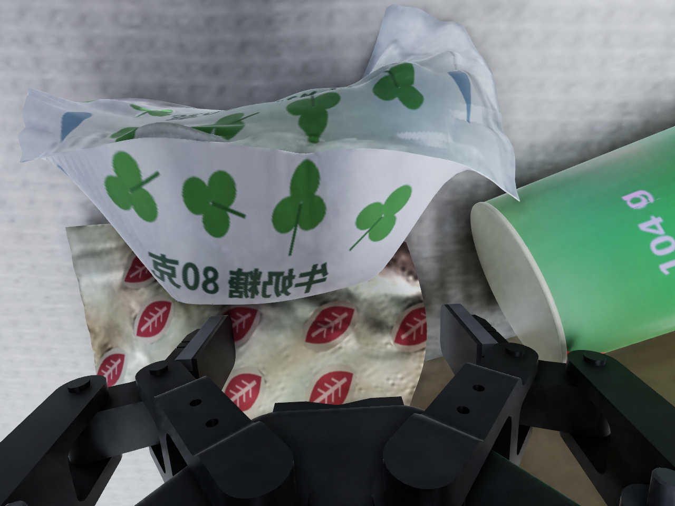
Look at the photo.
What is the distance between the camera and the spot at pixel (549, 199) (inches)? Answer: approx. 4.5 inches
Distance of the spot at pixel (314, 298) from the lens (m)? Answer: approx. 0.146 metres
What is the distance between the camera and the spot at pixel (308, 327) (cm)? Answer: approx. 14.7 centimetres
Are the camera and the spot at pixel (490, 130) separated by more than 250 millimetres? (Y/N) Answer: N
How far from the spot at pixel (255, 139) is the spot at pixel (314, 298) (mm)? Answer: approx. 78 millimetres
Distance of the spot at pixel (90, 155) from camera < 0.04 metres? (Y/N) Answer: N
